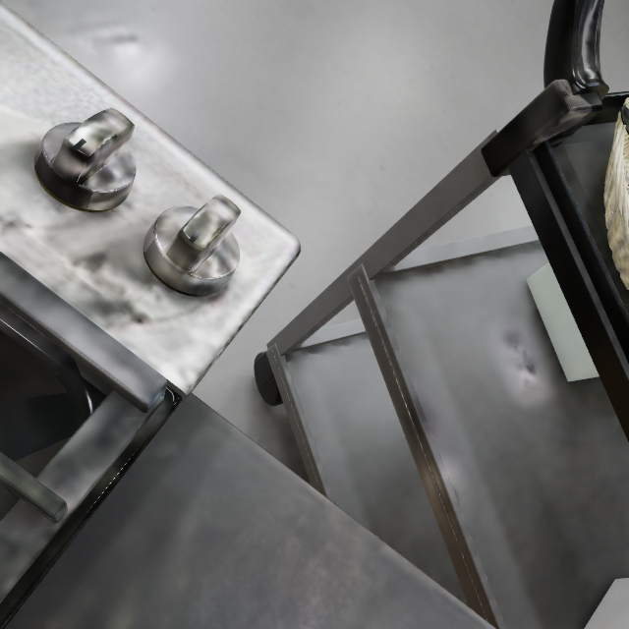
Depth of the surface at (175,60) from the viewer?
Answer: around 1.56 m
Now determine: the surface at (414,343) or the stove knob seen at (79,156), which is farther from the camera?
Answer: the surface at (414,343)
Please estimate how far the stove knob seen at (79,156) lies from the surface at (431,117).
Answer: around 1.54 m
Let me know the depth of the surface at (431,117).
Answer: around 1.78 m
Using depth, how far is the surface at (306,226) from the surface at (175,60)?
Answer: around 0.45 m
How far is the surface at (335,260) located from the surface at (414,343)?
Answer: around 0.61 m
